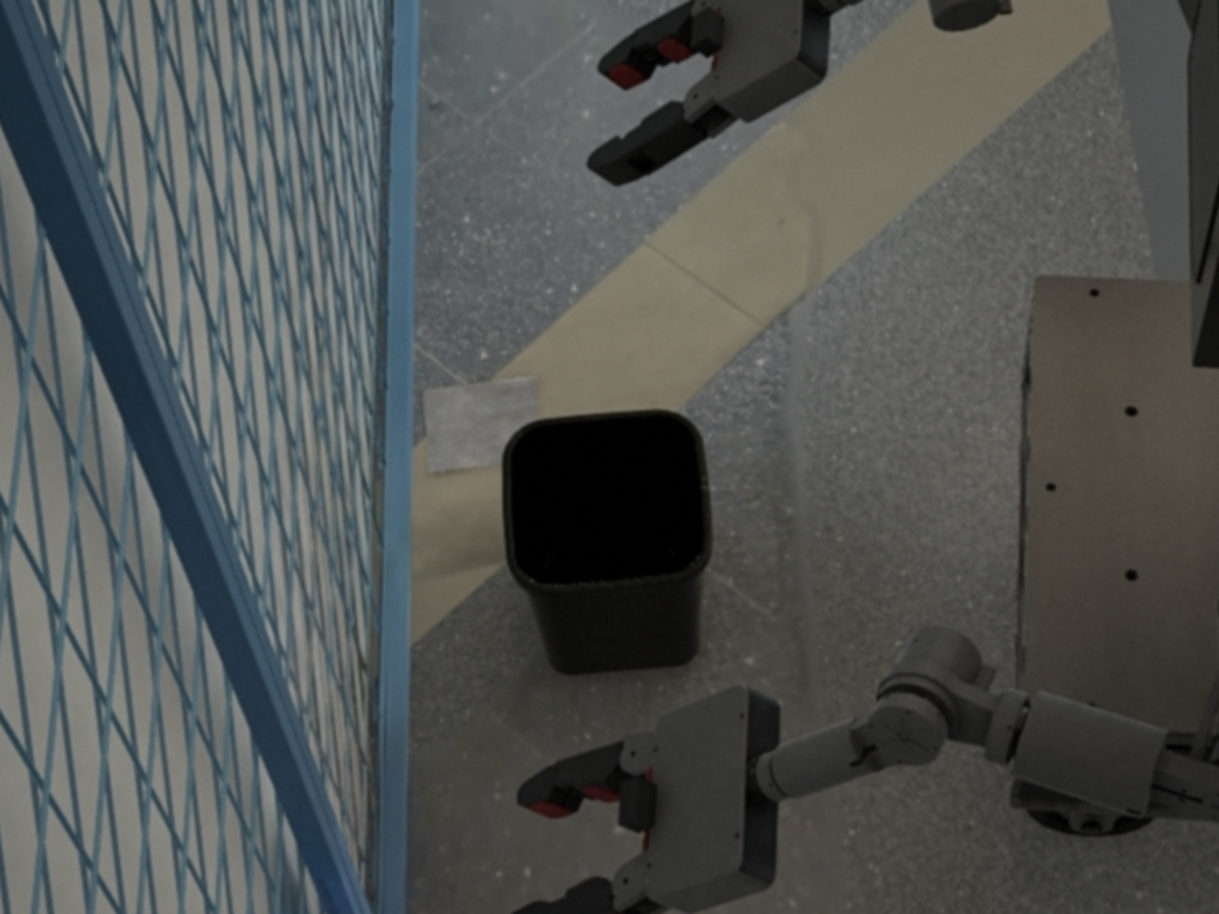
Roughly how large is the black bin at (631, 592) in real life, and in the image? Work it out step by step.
Physical size ≈ 29.6 cm
Edge pixels: (598, 413), (619, 671)
Size in pixels = √((619 − 598)² + (671 − 413)²) = 259 px
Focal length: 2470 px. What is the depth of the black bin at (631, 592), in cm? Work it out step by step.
Distance = focal length × physical size / size in pixels = 2470 × 29.6 / 259 = 282.3 cm
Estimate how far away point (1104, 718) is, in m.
1.946
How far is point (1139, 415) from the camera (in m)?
2.429
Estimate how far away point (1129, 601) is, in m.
2.325
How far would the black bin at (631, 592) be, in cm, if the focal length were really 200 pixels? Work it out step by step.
Distance = focal length × physical size / size in pixels = 200 × 29.6 / 259 = 22.9 cm
